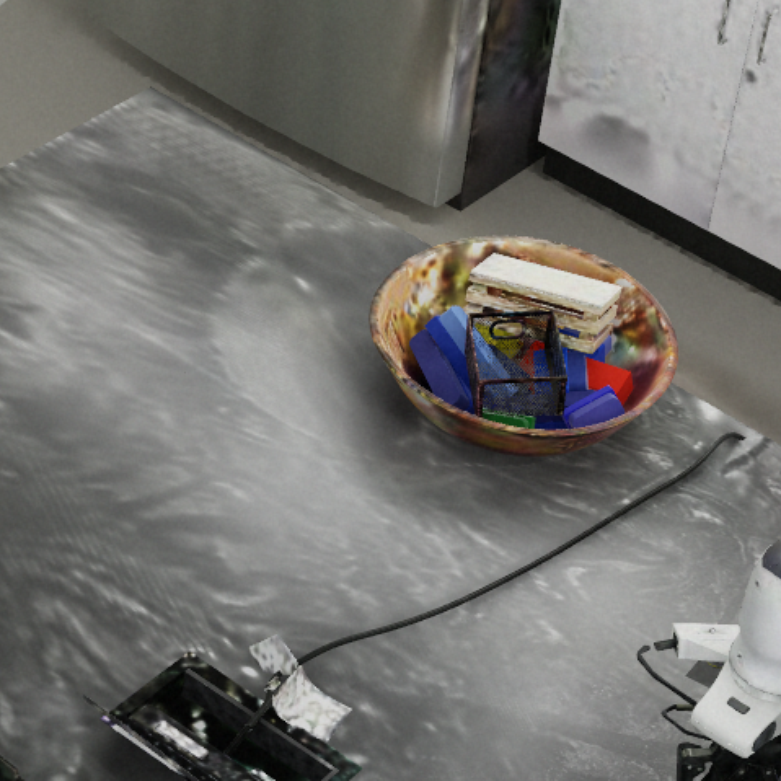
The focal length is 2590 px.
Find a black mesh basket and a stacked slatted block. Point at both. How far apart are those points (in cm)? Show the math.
Black mesh basket: pixel (560, 380), depth: about 285.6 cm
Stacked slatted block: pixel (594, 305), depth: about 295.3 cm
Gap across the image: about 8.8 cm
Depth gap = 295.3 - 285.6 = 9.7 cm
Distance = sqrt(gap across the image^2 + depth gap^2) = sqrt(8.8^2 + 9.7^2) = 13.1 cm
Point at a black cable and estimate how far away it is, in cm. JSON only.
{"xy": [307, 701], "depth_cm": 256.8}
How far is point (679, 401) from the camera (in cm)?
305.1
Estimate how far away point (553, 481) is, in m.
2.899
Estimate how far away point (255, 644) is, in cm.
257.8
